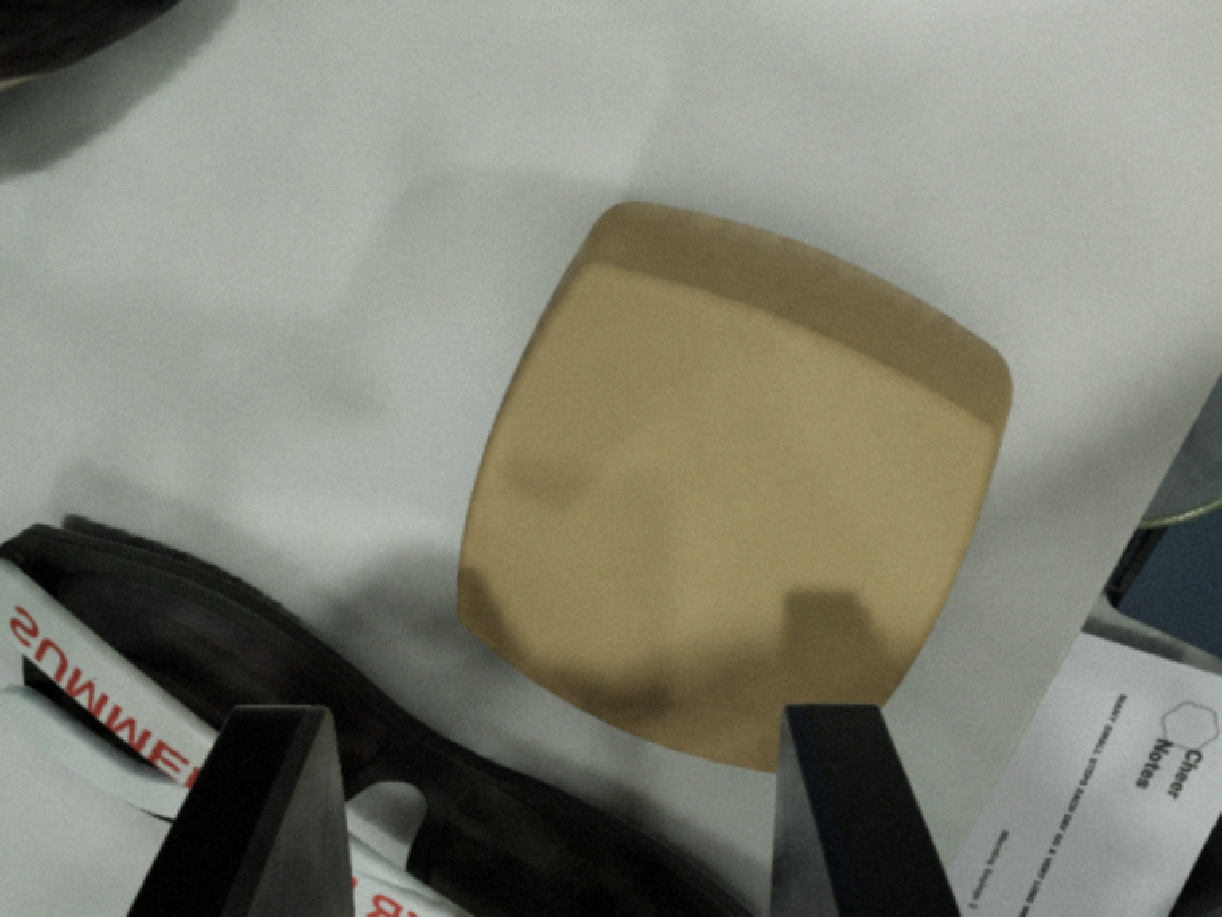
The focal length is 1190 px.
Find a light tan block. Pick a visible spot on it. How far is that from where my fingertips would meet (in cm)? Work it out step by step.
Where the fingertips would meet: pixel (561, 819), depth ≈ 9.1 cm
Light tan block: pixel (786, 459), depth ≈ 11.5 cm
Ahead = object depth - fingertip depth = 11.5 - 9.1 = 2.4 cm
Right of the fingertips ≈ 2.1 cm
Down from the fingertips ≈ -2.7 cm
Straight-line distance = sqrt(ahead^2 + right^2 + down^2) = sqrt(2.4^2 + 2.1^2 + (-2.7)^2) = 4.2 cm
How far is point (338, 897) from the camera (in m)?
0.09
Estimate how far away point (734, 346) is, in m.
0.11
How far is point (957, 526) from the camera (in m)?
0.12
